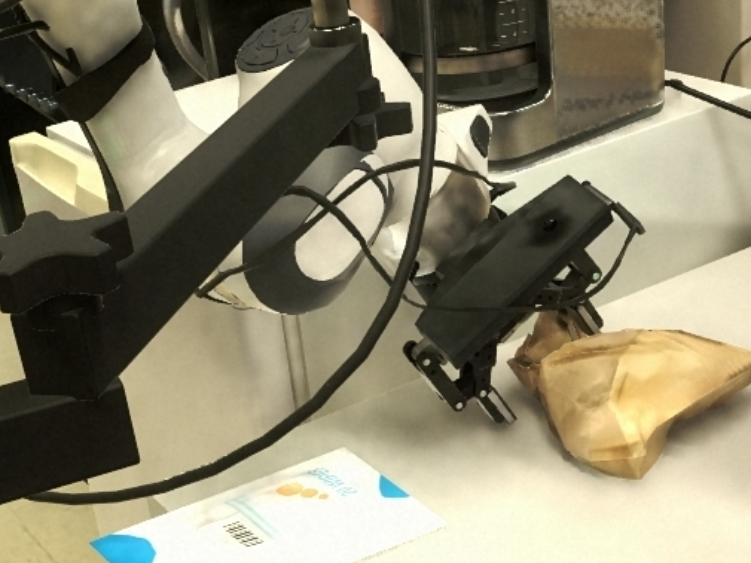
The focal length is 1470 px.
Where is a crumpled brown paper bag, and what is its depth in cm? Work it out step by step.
Location: (585, 381)
Opposite edges: (619, 477), (647, 329)
Size in pixels = sqrt((647 - 619)^2 + (477 - 329)^2) = 151 px
Actual size ≈ 10.8 cm
Depth = focal length * actual size / size in pixels = 1470 * 10.8 / 151 = 105.1 cm
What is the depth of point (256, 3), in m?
1.53
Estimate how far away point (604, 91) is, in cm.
118.1
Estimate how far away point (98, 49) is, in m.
0.86
